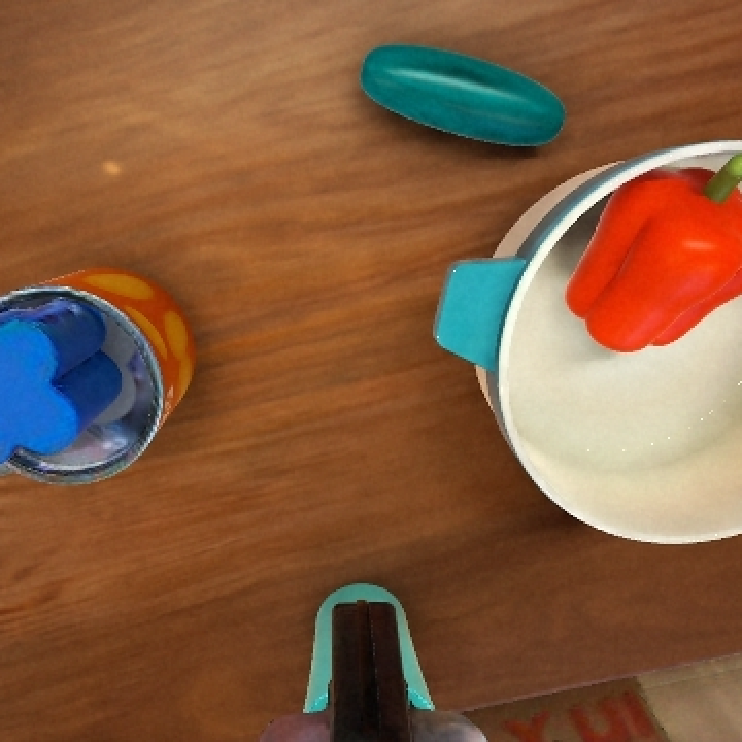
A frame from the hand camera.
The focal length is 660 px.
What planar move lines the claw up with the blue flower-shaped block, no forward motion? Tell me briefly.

86 mm left and 41 mm up should do it.

